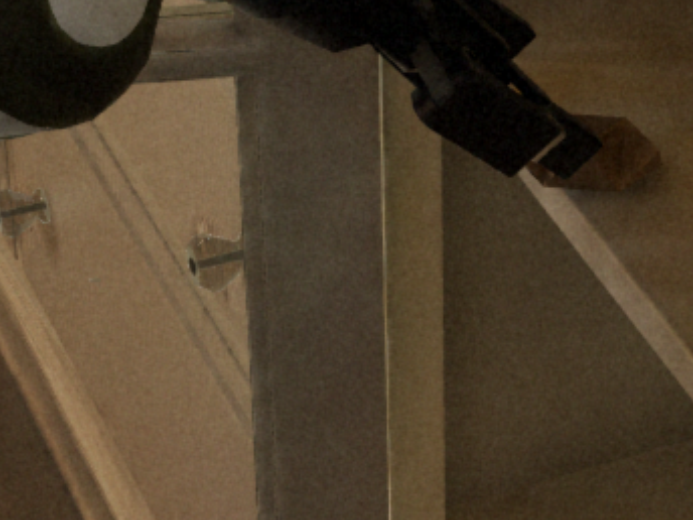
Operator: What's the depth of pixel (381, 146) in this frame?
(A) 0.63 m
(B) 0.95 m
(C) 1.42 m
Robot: C
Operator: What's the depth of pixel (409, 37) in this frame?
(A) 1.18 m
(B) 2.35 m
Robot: A
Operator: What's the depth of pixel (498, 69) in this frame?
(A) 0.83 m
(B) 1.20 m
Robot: B
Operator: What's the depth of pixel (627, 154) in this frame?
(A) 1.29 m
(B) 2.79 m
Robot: A
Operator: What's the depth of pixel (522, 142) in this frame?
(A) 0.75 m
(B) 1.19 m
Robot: B
